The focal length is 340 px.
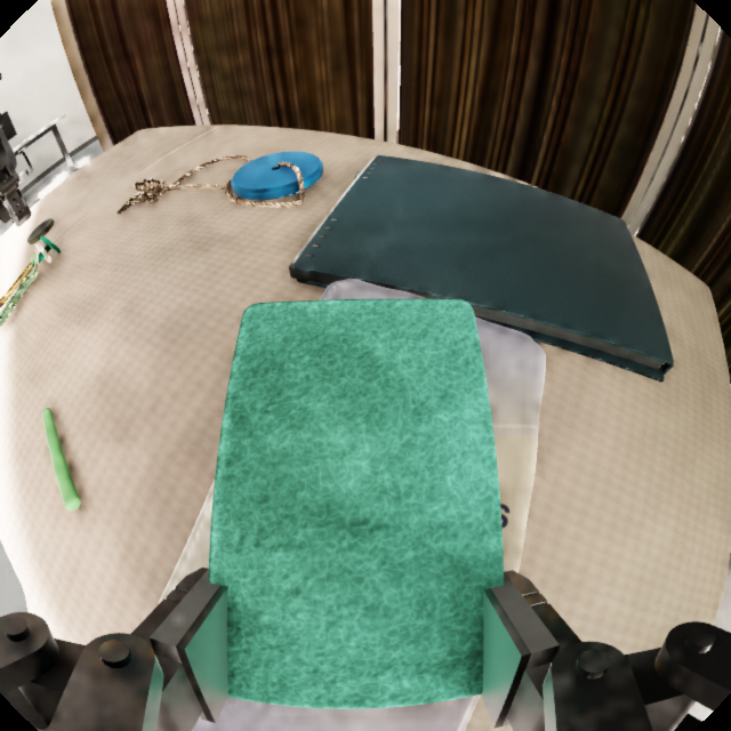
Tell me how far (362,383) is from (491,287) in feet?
0.573

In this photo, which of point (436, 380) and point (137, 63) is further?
point (137, 63)

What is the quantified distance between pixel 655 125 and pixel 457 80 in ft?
1.143

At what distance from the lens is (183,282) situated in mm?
246

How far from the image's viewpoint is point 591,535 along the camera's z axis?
0.141 m

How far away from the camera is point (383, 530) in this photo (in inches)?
2.32

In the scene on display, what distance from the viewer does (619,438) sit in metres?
0.170

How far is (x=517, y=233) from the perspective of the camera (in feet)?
0.823

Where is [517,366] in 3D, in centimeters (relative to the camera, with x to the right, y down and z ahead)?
(5.8, 0.0, 12.0)

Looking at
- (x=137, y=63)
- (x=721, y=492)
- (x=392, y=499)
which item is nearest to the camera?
(x=392, y=499)

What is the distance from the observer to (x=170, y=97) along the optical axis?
0.638 meters

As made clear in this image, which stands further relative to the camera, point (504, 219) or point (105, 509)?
point (504, 219)

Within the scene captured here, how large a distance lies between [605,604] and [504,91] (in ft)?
2.195

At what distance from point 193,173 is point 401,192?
0.981ft

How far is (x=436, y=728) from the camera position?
0.181 ft

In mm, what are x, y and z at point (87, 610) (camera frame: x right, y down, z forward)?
(-166, 146, 114)

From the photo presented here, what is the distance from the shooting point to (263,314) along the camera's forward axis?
85 mm
